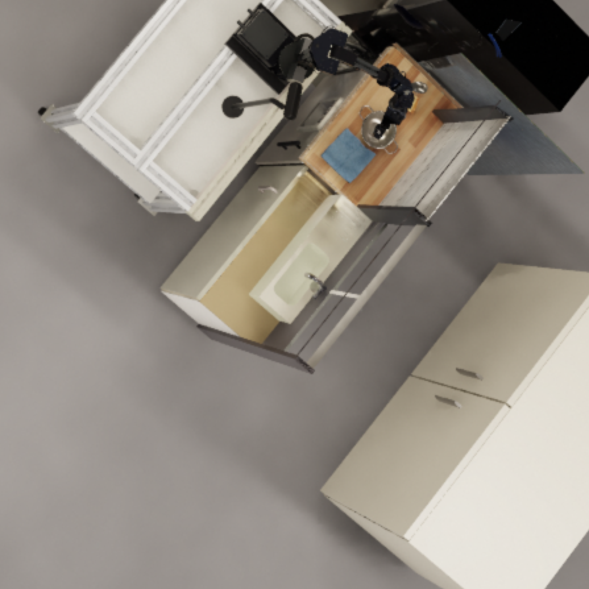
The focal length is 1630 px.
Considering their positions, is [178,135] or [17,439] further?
[17,439]

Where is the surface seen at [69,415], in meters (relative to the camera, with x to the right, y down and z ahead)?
(-0.631, 0.340, 4.554)

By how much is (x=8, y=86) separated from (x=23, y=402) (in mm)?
873

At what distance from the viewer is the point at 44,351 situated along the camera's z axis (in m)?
4.520

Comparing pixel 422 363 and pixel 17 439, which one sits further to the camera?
pixel 422 363

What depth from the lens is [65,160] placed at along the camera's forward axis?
450.4 centimetres

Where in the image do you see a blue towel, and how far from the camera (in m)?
[352,156], 4.217 m

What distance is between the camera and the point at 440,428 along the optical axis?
14.446ft

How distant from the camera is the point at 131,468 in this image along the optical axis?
181.86 inches

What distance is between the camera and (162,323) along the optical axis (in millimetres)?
4621

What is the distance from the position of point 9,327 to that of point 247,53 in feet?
3.399

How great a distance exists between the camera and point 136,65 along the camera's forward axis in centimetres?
408.4

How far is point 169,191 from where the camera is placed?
409.1cm

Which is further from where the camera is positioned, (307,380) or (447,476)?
(307,380)

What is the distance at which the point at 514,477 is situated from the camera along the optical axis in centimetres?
422.2

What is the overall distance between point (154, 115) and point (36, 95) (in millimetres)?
517

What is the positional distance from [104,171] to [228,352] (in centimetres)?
63.0

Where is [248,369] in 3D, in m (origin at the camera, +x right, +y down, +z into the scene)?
(-0.133, 0.217, 4.709)
